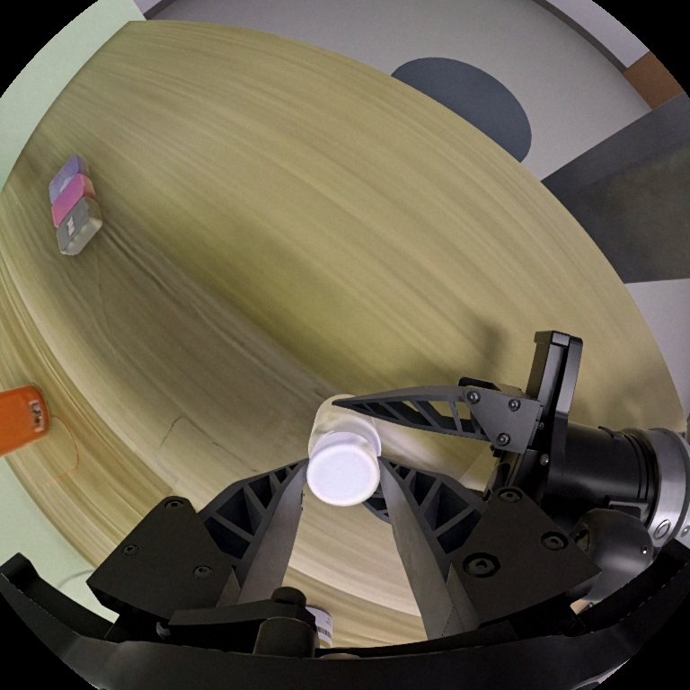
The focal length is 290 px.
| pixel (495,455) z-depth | 12.6 cm |
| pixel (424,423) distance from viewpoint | 11.9 cm |
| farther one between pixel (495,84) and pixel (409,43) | pixel (409,43) |
